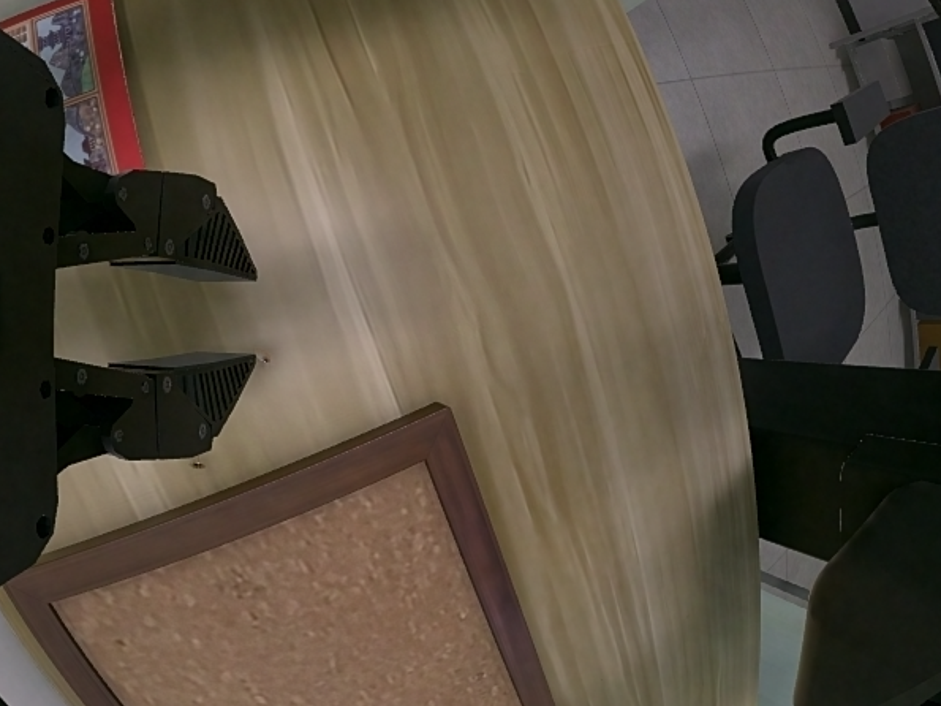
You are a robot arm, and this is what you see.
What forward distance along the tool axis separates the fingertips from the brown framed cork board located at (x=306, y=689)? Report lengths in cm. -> 6.9 centimeters.
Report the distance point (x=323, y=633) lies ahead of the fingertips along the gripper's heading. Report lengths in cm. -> 7.4 centimeters.
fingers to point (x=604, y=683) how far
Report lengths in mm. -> 437 millimeters.
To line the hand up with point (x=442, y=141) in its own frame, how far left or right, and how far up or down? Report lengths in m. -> Right 0.087 meters / up 0.110 meters.
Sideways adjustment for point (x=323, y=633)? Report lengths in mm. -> Right 17 millimeters.
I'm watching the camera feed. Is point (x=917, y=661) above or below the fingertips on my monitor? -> Below.
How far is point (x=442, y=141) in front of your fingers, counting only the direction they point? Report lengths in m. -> 0.116 meters.
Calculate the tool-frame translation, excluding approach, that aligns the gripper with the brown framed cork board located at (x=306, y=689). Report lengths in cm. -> Right 0.3 centimeters / down 23.6 centimeters.
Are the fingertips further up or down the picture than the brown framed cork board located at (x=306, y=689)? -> Up.
